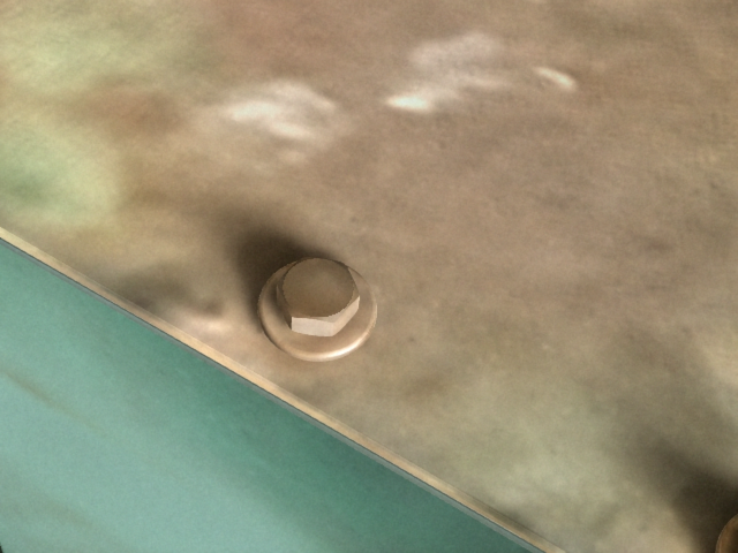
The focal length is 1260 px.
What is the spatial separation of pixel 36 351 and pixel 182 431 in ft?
0.201

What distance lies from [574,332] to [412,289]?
0.034 meters

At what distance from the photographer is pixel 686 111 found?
0.956 feet

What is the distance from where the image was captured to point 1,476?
56.2 centimetres

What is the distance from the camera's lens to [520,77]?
294mm

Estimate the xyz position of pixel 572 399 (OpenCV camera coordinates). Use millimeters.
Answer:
(40, 24, 246)

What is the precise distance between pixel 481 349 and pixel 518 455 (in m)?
0.024

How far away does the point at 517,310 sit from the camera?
25.7cm

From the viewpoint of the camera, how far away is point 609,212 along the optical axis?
27.3 centimetres

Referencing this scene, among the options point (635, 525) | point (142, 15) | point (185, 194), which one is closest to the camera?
point (635, 525)

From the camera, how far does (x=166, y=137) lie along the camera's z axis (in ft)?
0.907

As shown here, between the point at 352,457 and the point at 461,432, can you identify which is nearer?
the point at 461,432

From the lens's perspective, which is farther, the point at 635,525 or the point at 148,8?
the point at 148,8

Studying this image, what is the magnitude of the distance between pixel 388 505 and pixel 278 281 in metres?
0.134

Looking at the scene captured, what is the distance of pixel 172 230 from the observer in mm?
263

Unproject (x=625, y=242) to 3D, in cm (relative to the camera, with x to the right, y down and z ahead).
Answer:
(5.5, -0.7, 26.9)

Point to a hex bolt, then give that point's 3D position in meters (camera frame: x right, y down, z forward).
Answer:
(315, 289), at (-0.011, 0.003, 0.246)

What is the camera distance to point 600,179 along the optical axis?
278 millimetres
